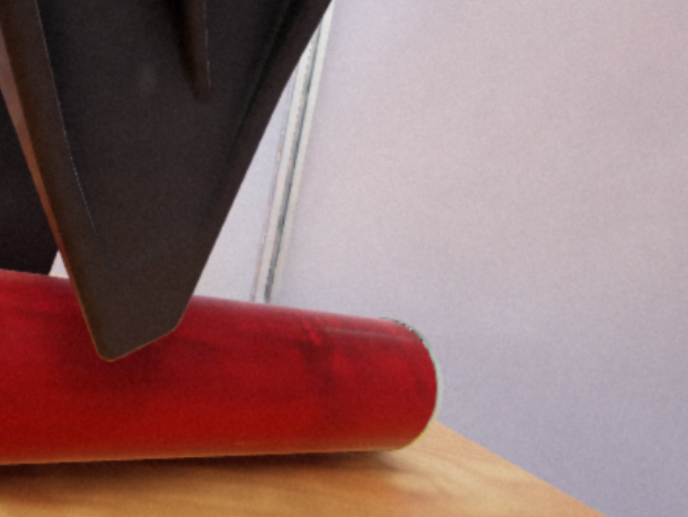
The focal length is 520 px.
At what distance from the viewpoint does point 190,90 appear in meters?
0.066

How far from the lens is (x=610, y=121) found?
0.972ft

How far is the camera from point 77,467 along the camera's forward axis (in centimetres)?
9.6

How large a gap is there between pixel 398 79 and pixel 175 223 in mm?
454

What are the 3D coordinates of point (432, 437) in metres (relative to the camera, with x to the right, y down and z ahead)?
(0.025, 0.065, 0.204)

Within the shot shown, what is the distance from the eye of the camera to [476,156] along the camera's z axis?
1.234 ft

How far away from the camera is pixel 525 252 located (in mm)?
322

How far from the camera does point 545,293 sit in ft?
0.996

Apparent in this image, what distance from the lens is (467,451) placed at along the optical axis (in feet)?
0.643

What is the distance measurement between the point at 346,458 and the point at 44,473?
0.287ft

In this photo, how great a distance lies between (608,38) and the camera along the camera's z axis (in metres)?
0.309

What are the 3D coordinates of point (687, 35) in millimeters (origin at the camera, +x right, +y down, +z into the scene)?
(119, -85, 275)

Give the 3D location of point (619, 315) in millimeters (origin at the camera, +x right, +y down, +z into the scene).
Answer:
(100, 26, 268)

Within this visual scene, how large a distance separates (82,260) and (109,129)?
1.6 cm

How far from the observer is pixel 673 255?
10.07 inches
